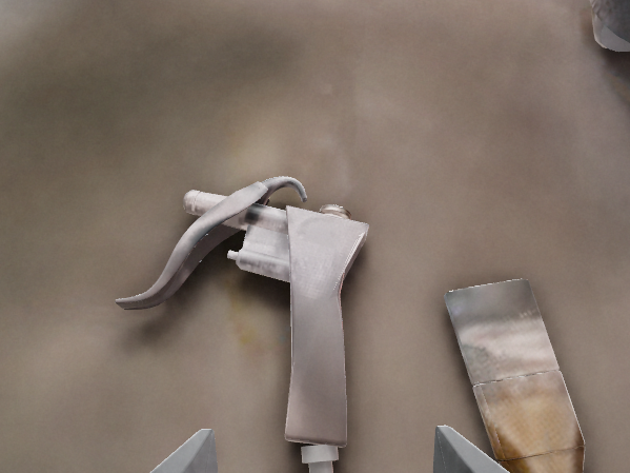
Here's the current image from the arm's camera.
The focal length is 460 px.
[request] What left/right and up/down correction puts the air blow gun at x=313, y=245 dead ahead of the jaws (inches)?
[reply] left by 0.1 and up by 0.5
[request] Where along the depth axis is the air blow gun, counting from the camera (inches)?
[reply] 8.1
[request] What forward advance puts the fingertips level with pixel x=510, y=302 (inches)?
[reply] 3.7
[request] Estimate the left/right move needed to align the gripper with pixel x=510, y=302. Report lengths in inches.
[reply] right by 3.2
[request] Would you say the wooden handled brush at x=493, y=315 is left or right of the gripper?
[reply] right
